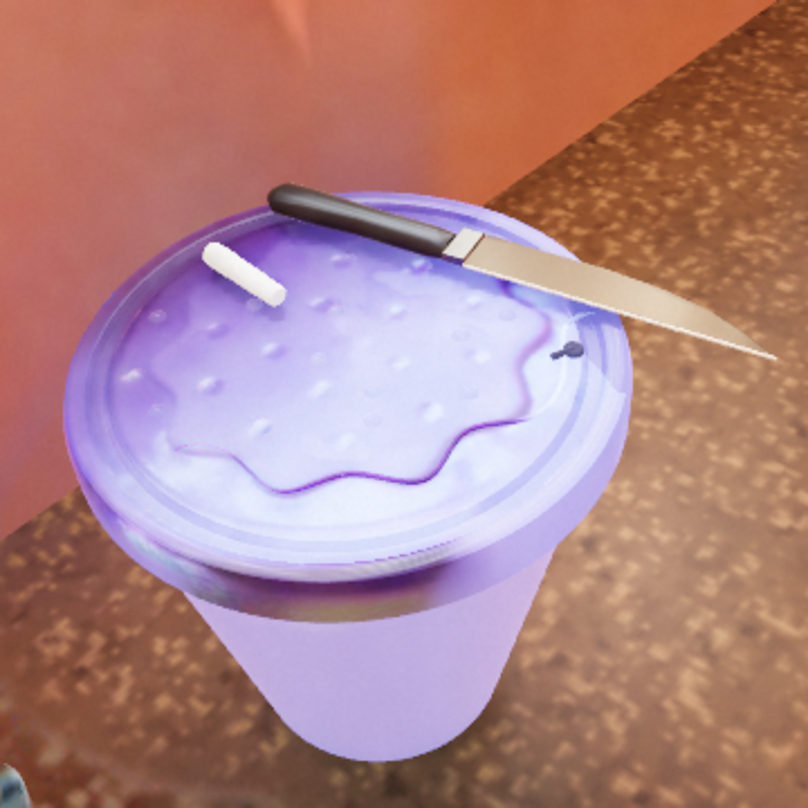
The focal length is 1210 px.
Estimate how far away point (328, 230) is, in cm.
55.4
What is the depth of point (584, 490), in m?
0.43
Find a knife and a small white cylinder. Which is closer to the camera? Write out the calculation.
Knife: pixel (708, 324), depth ~ 47.1 cm
Small white cylinder: pixel (232, 268), depth ~ 52.1 cm
Compare the depths: 47.1 < 52.1
Closer to the camera: knife
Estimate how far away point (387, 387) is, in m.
0.48
